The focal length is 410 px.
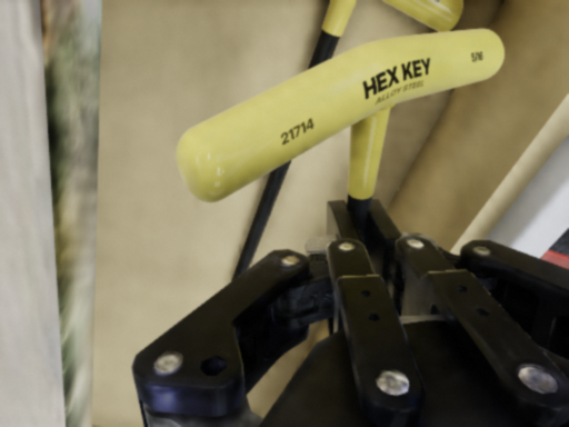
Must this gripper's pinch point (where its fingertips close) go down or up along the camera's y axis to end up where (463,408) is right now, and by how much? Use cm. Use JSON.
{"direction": "down", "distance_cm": 3.3}

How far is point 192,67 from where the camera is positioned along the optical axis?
0.271m

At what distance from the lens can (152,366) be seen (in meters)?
0.084

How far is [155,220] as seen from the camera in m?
0.352

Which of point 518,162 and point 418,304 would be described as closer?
point 418,304

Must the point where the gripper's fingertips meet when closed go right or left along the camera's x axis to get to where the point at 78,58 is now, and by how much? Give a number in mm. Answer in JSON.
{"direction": "left", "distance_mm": 90}

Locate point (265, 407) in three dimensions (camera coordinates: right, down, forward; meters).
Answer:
(-0.025, 0.254, 0.539)

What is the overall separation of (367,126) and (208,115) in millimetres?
186

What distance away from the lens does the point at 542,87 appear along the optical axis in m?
0.190

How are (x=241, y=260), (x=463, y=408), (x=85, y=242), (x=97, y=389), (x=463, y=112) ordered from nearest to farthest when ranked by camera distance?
(x=463, y=408), (x=85, y=242), (x=463, y=112), (x=241, y=260), (x=97, y=389)

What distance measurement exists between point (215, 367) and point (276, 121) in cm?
5.7

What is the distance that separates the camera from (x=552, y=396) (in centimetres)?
7.0

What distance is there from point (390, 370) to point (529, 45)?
0.203 m

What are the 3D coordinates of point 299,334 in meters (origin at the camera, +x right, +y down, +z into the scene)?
(0.005, 0.037, 0.126)

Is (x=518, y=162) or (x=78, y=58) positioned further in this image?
(x=518, y=162)

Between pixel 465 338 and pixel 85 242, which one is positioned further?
pixel 85 242

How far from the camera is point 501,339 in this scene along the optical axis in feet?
0.272

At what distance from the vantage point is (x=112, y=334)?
0.453 m

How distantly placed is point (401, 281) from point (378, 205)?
36mm

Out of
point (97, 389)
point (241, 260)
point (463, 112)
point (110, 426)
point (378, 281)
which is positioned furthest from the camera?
point (110, 426)

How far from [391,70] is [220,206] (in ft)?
0.795

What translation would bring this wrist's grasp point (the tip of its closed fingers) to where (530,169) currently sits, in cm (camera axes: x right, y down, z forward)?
(9.0, -2.4, 2.4)

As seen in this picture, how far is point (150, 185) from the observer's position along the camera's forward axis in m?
0.330

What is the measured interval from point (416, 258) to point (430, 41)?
0.219ft

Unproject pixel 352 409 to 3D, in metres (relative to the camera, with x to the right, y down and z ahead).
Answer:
(0.013, 0.036, 0.076)

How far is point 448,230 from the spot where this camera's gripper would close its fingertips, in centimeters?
9.3

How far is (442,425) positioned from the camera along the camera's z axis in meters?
0.072
